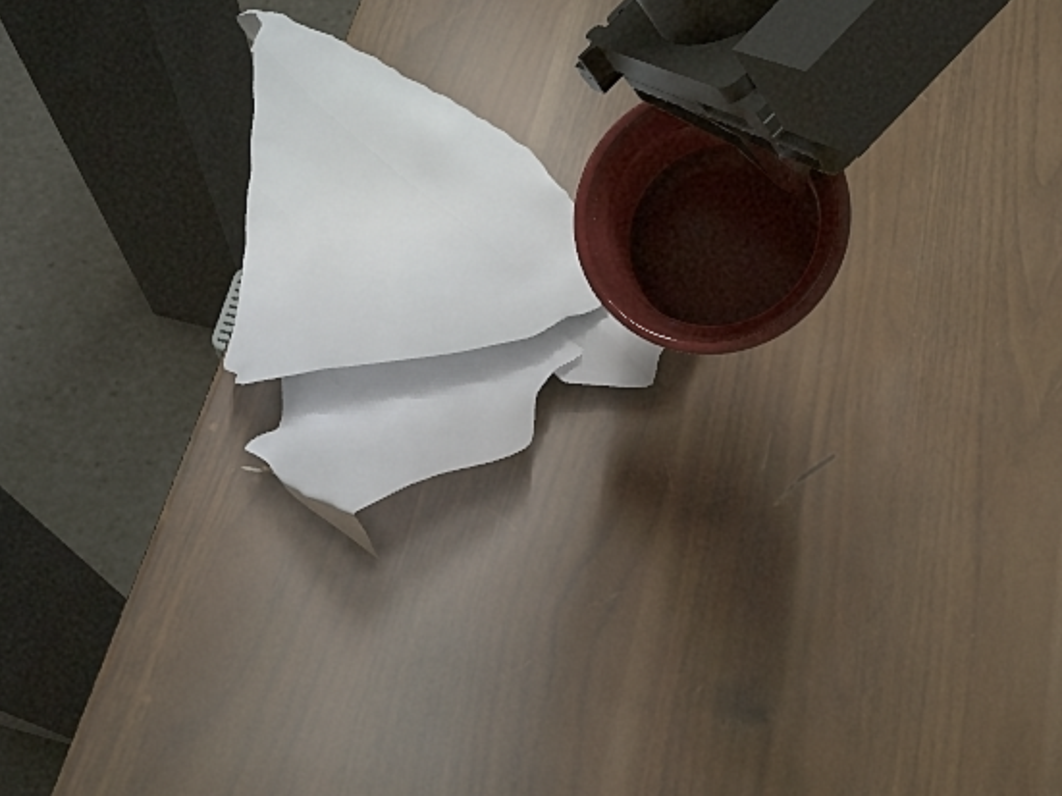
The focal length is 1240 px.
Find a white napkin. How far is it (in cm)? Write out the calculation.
Position in the image: (430, 278)
Endpoints: (231, 336), (525, 148)
Apparent size = sqrt((525 - 231)^2 + (336 - 148)^2) = 349 px
Physical size: about 16.7 cm
Distance = focal length * physical size / apparent size = 1240 * 16.7 / 349 = 59.3 cm
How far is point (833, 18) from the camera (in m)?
0.25
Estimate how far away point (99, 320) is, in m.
1.54
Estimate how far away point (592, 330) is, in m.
0.57
